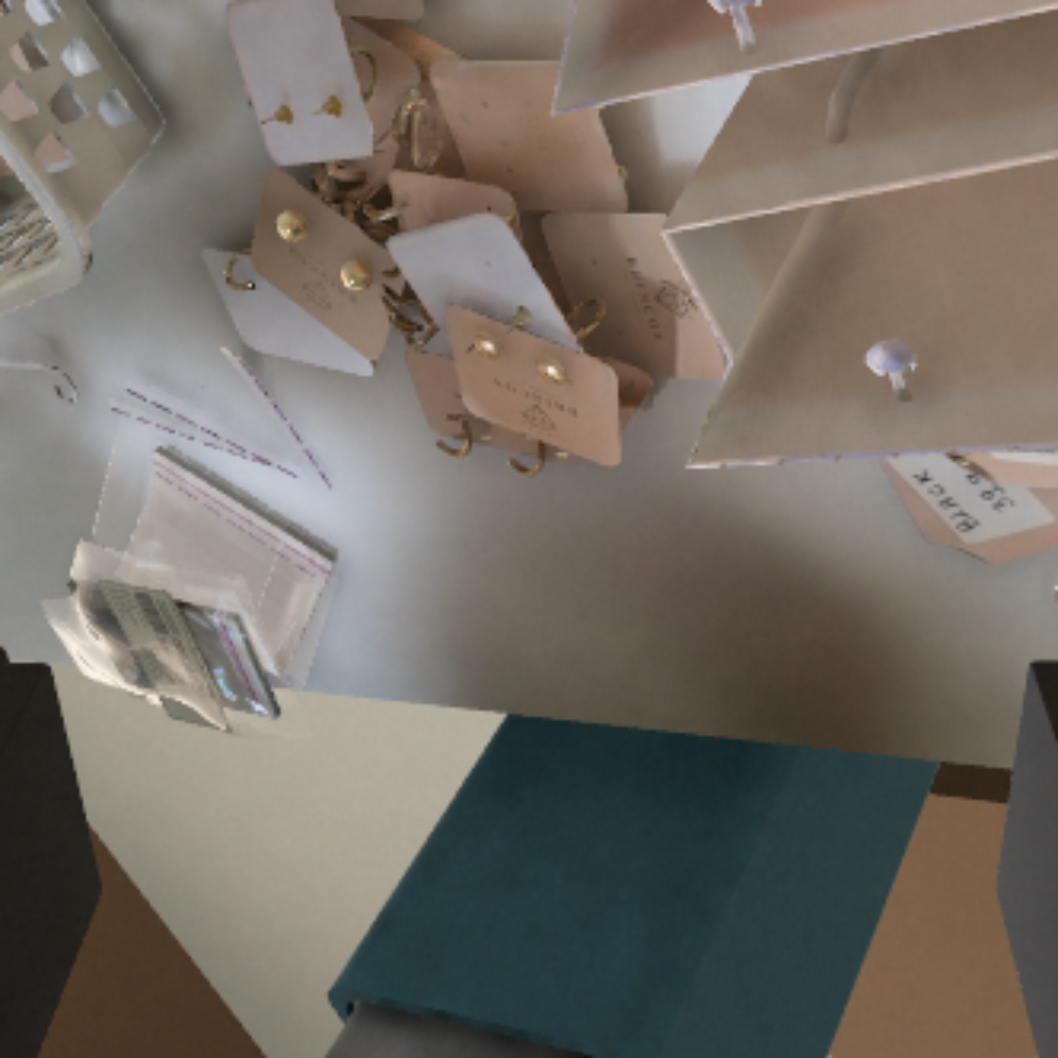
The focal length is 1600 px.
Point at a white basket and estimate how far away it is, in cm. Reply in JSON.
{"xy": [87, 78], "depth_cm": 44.2}
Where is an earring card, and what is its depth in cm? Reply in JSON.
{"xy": [527, 399], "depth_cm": 42.2}
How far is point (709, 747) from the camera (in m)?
0.633
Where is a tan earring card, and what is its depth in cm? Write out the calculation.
Location: (317, 259)
Edges: (258, 212), (388, 313)
Apparent span = √((388 − 258)² + (313 − 212)²) = 165 px
Actual span ≈ 4.8 cm
Distance from the camera = focal length × actual span / apparent span = 1600 × 4.8 / 165 = 46.5 cm
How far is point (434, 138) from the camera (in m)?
0.425
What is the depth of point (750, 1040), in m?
0.597
